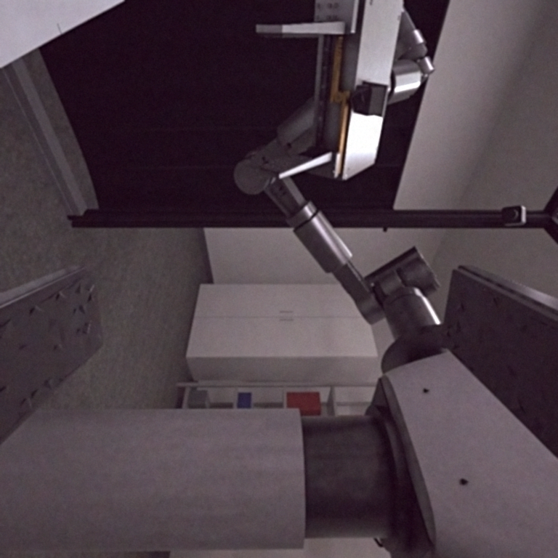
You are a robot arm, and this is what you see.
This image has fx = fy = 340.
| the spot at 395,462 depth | 388 mm |
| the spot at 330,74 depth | 334 mm |
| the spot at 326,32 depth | 278 mm |
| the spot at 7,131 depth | 1096 mm |
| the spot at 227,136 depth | 1405 mm |
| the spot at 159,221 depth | 1448 mm |
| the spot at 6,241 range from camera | 1093 mm |
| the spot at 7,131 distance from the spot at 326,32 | 1248 mm |
